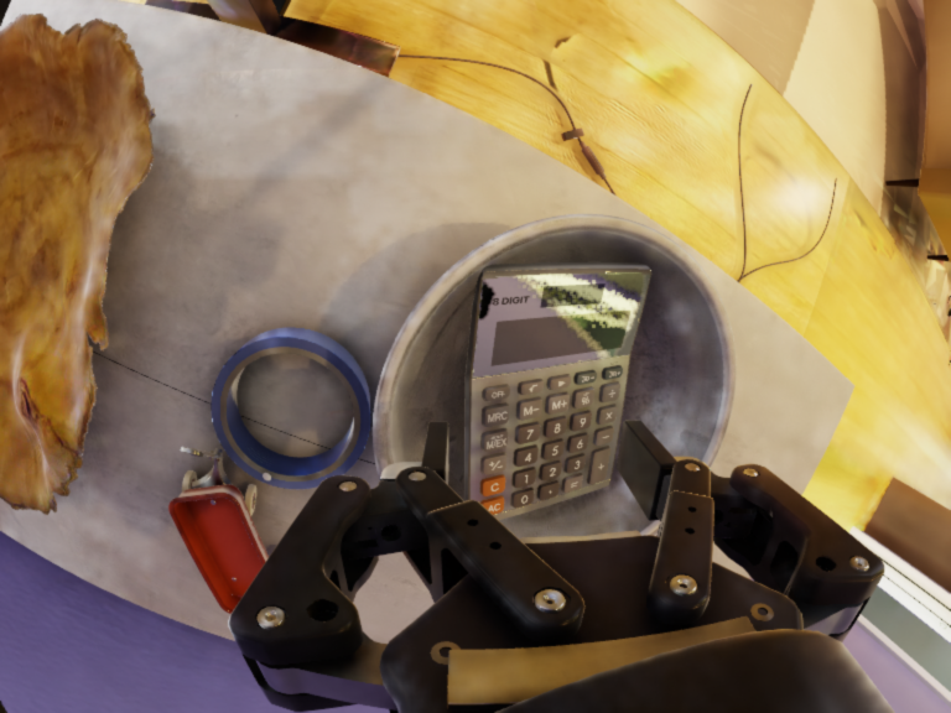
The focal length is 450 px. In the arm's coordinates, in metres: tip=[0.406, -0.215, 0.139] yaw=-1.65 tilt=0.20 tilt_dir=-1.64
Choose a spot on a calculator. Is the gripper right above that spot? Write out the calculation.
Calculator: at (547, 442)
Where the gripper would land: (502, 397)
Error right in the picture ~ 0.030 m
Error up in the picture ~ -0.032 m
Picture right, in the arm's axes = (cos(yaw), sin(yaw)) = (cos(-1.65), sin(-1.65)) = (-0.079, -0.997)
Picture up, in the arm's axes = (-sin(yaw), cos(yaw)) = (0.997, -0.079)
Move = error right * picture right + error up * picture up = 0.030 * (-0.079, -0.997) + (-0.032) * (0.997, -0.079) = (-0.034, -0.027) m
New position = tip + move = (0.406, -0.215) + (-0.034, -0.027) = (0.372, -0.242) m
Distance to move = sqrt((-0.034)**2 + (-0.027)**2) = 0.043 m
Lined up (within 0.02 m)? 0.043 >= 0.02, so no
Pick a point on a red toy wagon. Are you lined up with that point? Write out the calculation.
Red toy wagon: at (216, 519)
Where the gripper would land: (502, 397)
Error right in the picture ~ -0.171 m
Error up in the picture ~ -0.091 m
Picture right, in the arm's axes = (cos(yaw), sin(yaw)) = (cos(-1.65), sin(-1.65)) = (-0.079, -0.997)
Picture up, in the arm's axes = (-sin(yaw), cos(yaw)) = (0.997, -0.079)
Move = error right * picture right + error up * picture up = -0.171 * (-0.079, -0.997) + (-0.091) * (0.997, -0.079) = (-0.077, 0.178) m
New position = tip + move = (0.406, -0.215) + (-0.077, 0.178) = (0.329, -0.037) m
Distance to move = sqrt((-0.077)**2 + 0.178**2) = 0.194 m
Lined up (within 0.02 m)? 0.194 >= 0.02, so no
